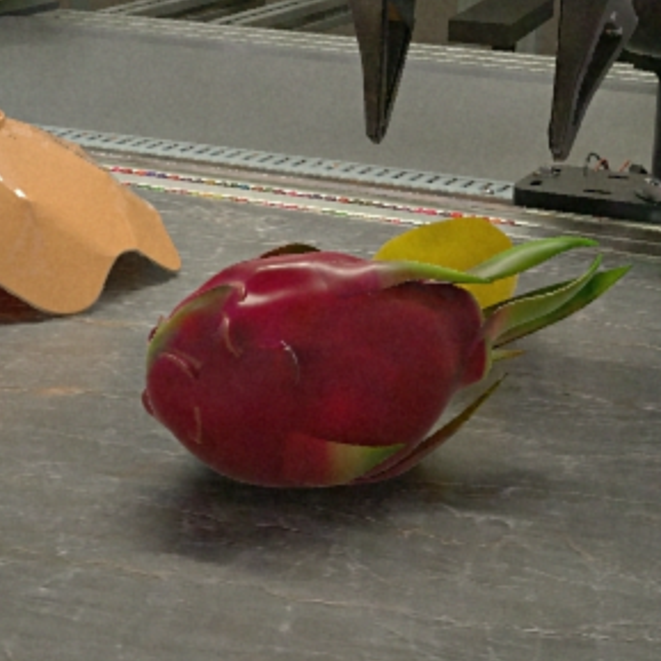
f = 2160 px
What is the distance between the camera and the red dragon fruit at (280, 408)? Report lengths in inches. Just the number.
Answer:
29.4
How far away from the viewer does pixel (10, 625) sit? Report lengths in inches. Just the number.
Answer:
25.9
closer to camera: pixel (488, 383) or pixel (259, 346)?
Answer:
pixel (259, 346)
Which is nearer in depth, pixel (449, 362) or pixel (502, 14)?
Answer:
pixel (449, 362)
How far away does pixel (614, 586) sit from the point where this was shot? Report lengths in inches. Just the number.
Answer:
28.0
Camera-to-pixel (392, 362) range? Report lengths in inches. Just the number.
Answer:
29.9
